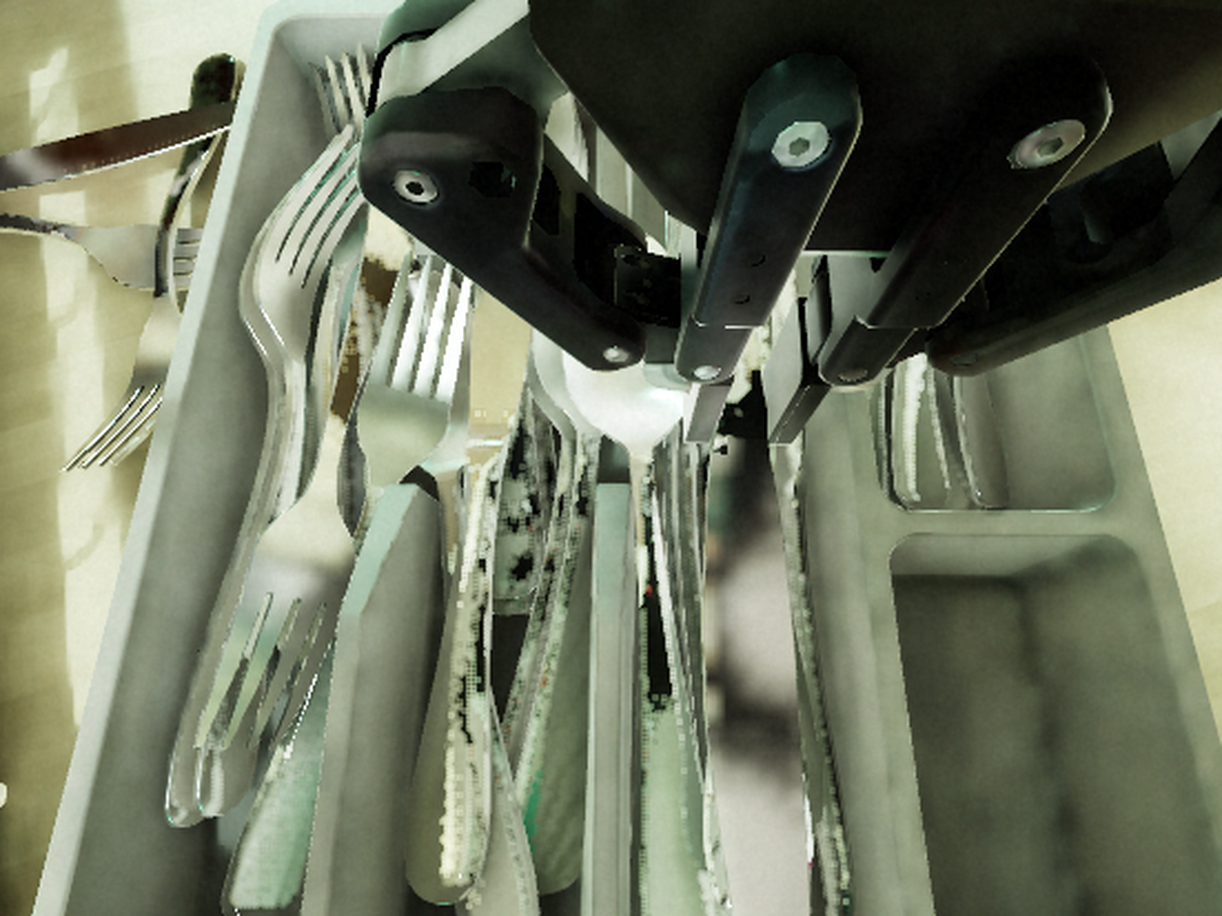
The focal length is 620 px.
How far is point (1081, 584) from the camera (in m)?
0.165
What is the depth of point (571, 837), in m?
0.166
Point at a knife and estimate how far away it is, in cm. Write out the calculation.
Pixel: (746, 719)
Endpoints: (703, 697), (797, 690)
Size in the image = √((797 - 703)² + (697 - 690)²) = 94 px
Physical size ≈ 2.1 cm
Depth = focal length × physical size / size in the image = 620 × 2.1 / 94 = 13.9 cm
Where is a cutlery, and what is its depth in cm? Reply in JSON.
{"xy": [546, 797], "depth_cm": 16.6}
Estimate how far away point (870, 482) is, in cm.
15.5
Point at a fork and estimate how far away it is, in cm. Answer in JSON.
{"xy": [138, 415], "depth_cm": 20.3}
